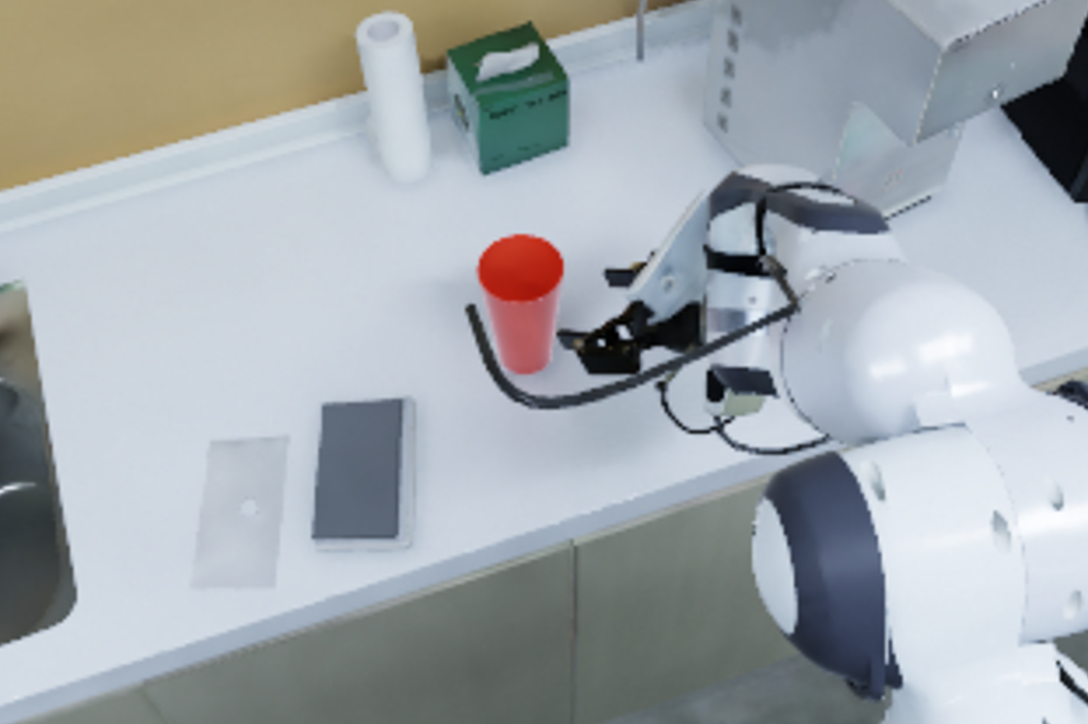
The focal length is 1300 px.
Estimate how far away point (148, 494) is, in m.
1.347
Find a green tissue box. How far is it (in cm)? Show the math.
Position in the image: (491, 106)
Opposite edges: (487, 35), (531, 157)
Span in the image = √((531 − 487)² + (157 − 35)²) = 130 px
Actual span ≈ 15.1 cm
Depth = focal length × actual span / span in the image = 1300 × 15.1 / 130 = 151.0 cm
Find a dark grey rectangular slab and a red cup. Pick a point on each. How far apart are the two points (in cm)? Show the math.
Dark grey rectangular slab: at (369, 508), depth ≈ 129.9 cm
Red cup: at (523, 337), depth ≈ 133.4 cm
Offset in the image plane ≈ 23.2 cm
Depth offset = 133.4 − 129.9 = 3.5 cm
Total distance = √(offset in the image plane² + depth offset²) = √(23.2² + 3.5²) = 23.5 cm
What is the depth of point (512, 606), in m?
1.466
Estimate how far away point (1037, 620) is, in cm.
60.8
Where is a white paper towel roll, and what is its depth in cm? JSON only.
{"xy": [400, 138], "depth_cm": 150.4}
